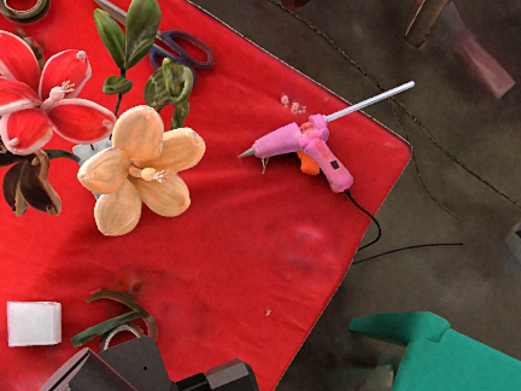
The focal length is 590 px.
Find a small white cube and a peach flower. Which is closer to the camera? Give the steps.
Small white cube: pixel (24, 317), depth ~ 65.4 cm
Peach flower: pixel (146, 133), depth ~ 50.2 cm
Compare the depths: 50.2 < 65.4
Closer: peach flower
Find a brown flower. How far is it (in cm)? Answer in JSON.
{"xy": [29, 170], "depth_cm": 58.4}
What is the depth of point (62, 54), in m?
0.54
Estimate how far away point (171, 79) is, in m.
0.52
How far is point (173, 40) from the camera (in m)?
0.77
